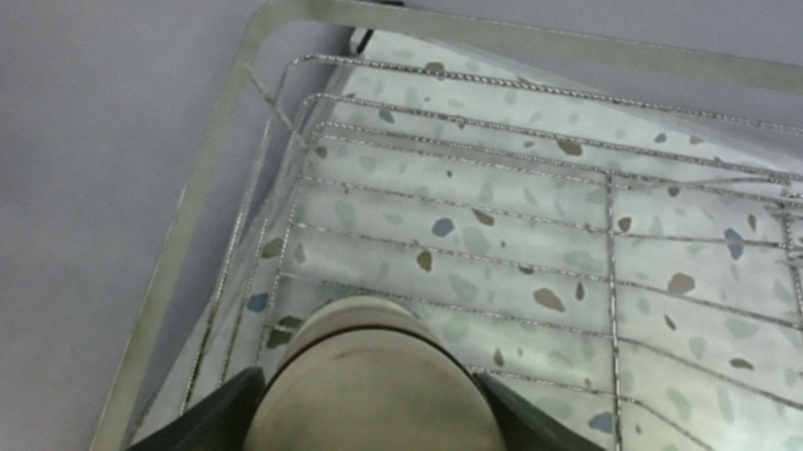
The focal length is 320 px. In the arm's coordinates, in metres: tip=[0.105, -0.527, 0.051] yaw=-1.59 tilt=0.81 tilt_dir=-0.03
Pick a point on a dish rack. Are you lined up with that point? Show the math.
Dish rack: at (735, 74)
Going straight down, the gripper lands at: (362, 327)
Gap right in the image ≈ 0.157 m
Gap up in the image ≈ 0.110 m
Image right, in the arm's axes = (cos(yaw), sin(yaw)) = (cos(-1.59), sin(-1.59)) = (-0.019, -1.000)
Image up, in the arm's axes = (-sin(yaw), cos(yaw)) = (1.000, -0.019)
Move = gap right × image right + gap up × image up = 0.157 × (-0.019, -1.000) + 0.110 × (1.000, -0.019) = (0.107, -0.159) m
Target = tip + move = (0.105, -0.527) + (0.107, -0.159) = (0.212, -0.686) m
Length of the move = √(0.107² + (-0.159)²) = 0.192 m
Lined up (within 0.02 m)? 0.192 ≥ 0.02, so no
